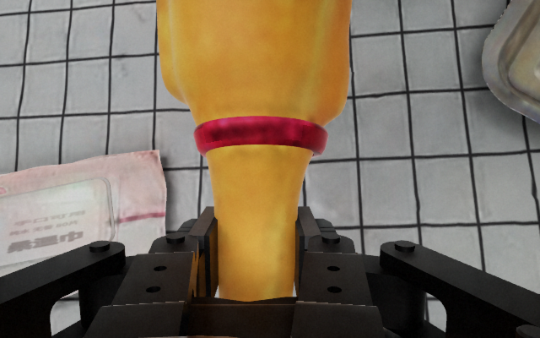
Of the spot at (54,269) and the spot at (218,210), is the latter farther from the camera? Reply YES or NO.
Answer:
YES.
Of the spot at (380,313) and the spot at (278,249), is the latter farther from the camera? Reply YES or NO.
Answer:
YES.
How far away from the viewer does the spot at (256,284) sit? Write numbers in words.
Answer:
Twelve centimetres.
Tell me the distance from the viewpoint to the spot at (198,47). Write numbers in words.
Answer:
Twelve centimetres.
distance camera the spot at (297,285)
Write numbers in words.
Answer:
Twelve centimetres.
